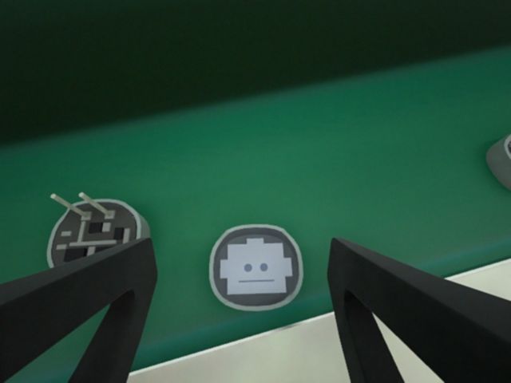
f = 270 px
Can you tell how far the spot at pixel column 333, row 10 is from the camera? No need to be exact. It's roughly 15 cm from the lens.
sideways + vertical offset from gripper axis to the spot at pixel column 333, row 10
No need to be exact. Aligning the claw with the spot at pixel column 333, row 10 in gripper coordinates takes 5 cm right and 8 cm up.
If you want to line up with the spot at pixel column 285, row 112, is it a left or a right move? I'd say right.
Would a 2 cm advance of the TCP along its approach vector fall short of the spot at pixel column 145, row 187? yes
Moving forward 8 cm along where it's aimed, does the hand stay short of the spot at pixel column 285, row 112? no
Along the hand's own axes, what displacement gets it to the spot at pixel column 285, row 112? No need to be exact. Shift 2 cm right, 3 cm up and 6 cm forward.
